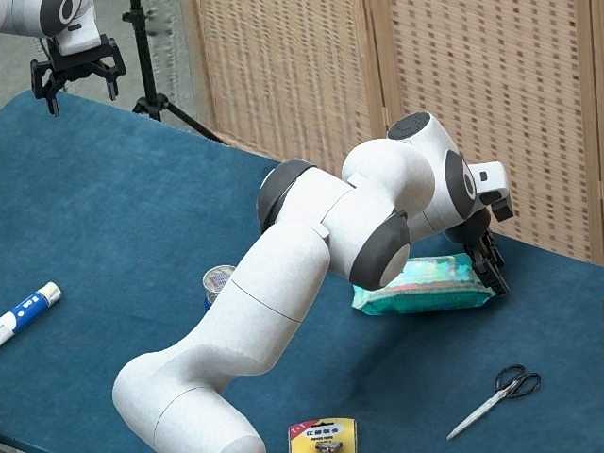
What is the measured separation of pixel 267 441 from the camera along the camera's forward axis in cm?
429.4

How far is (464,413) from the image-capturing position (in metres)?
4.29

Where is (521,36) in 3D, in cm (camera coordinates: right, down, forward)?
(38.6, -33.5, 518.6)

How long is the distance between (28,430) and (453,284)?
0.68 metres

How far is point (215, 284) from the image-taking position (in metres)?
4.34

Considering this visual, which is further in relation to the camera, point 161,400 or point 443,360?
point 443,360

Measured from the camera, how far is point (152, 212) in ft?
15.47

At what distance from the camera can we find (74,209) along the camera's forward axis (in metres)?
4.74

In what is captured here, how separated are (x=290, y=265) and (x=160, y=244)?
0.90 metres

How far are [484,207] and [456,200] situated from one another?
0.14m

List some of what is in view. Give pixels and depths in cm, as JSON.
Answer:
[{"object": "black tripod", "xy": [151, 97], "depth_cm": 550.9}, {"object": "black handled scissors", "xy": [473, 417], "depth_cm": 427.8}]

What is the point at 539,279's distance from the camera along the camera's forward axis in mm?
4496

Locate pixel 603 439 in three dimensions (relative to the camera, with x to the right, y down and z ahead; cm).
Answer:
(43.2, 30.5, 422.4)

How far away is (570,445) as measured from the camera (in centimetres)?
422.1

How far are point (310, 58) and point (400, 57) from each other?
0.742 feet

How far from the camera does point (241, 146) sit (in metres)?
5.90

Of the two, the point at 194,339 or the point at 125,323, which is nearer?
the point at 194,339
